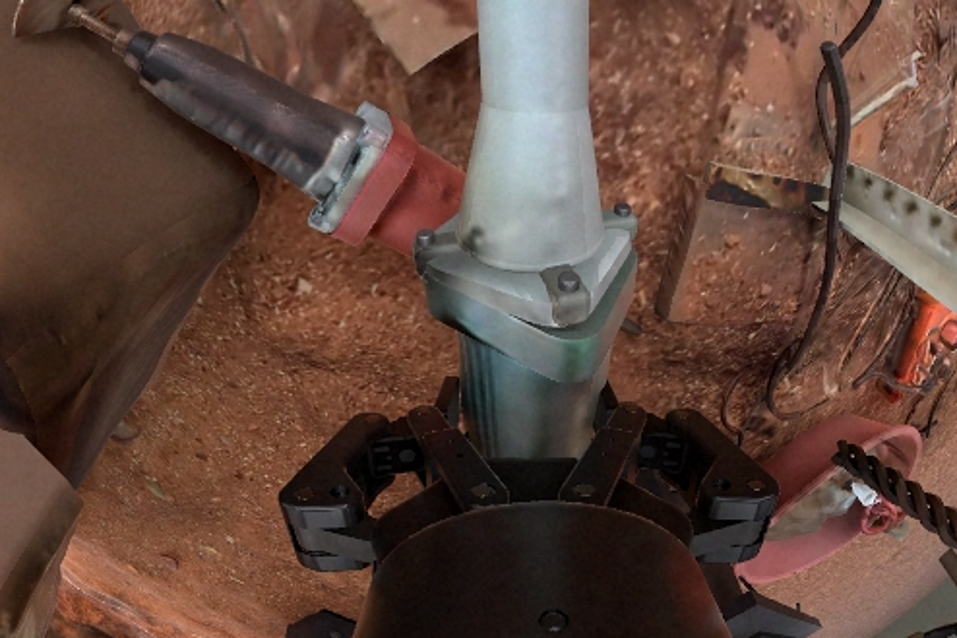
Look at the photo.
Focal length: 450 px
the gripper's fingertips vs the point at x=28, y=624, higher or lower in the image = higher
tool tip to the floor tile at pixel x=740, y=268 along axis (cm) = 12.0
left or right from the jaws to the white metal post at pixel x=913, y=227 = right
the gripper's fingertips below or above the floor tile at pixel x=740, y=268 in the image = below
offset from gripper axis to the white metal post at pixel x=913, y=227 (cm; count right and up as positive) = [24.4, 8.0]
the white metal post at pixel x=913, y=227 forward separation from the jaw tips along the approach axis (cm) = 1.0
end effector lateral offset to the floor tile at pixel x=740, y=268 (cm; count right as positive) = 17.0
